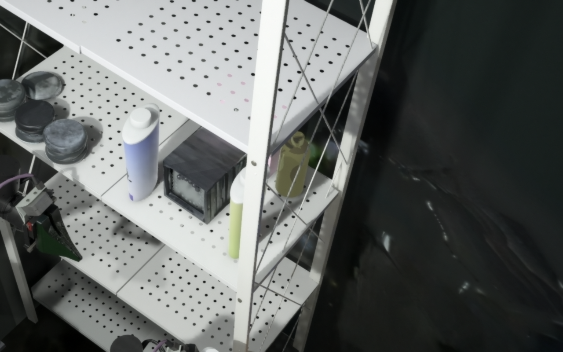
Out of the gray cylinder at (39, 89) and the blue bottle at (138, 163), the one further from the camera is the gray cylinder.
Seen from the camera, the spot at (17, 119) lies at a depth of 1.58 m.
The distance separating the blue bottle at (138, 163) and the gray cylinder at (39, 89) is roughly 0.39 m.
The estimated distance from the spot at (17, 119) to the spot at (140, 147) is 0.33 m.
